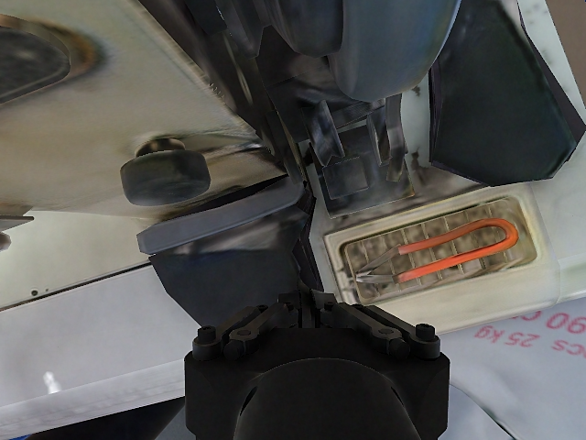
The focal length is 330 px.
**Question:** what depth is the sewing machine mechanism @ x=376, y=159 at
A) 245 mm
B) 498 mm
C) 120 mm
D) 1011 mm
**Answer:** A)

**Question:** Could you check which is nearer to the camera, the spot at pixel x=289, y=314 or the orange thread snips @ x=401, y=249?
A) the spot at pixel x=289, y=314
B) the orange thread snips @ x=401, y=249
**Answer:** A)

**Question:** Does the camera see the spot at pixel x=146, y=233 from a shorter distance than the spot at pixel x=399, y=368?
A) No
B) Yes
**Answer:** A)

**Question:** How far is the orange thread snips @ x=401, y=249 away from the grey flat bar @ x=162, y=231?
A) 91 mm
B) 173 mm
**Answer:** B)

**Question:** Give the depth of the grey flat bar @ x=162, y=231 relative to the camera.
A) 428 mm
B) 228 mm
**Answer:** B)

**Question:** Ranking the spot at pixel x=183, y=132 and the spot at pixel x=537, y=104 by distance from the camera, which comes out farther?
A) the spot at pixel x=183, y=132
B) the spot at pixel x=537, y=104
**Answer:** B)

**Question:** How much distance separates the camera from the spot at pixel x=280, y=270?
A) 236 mm
B) 144 mm
**Answer:** A)

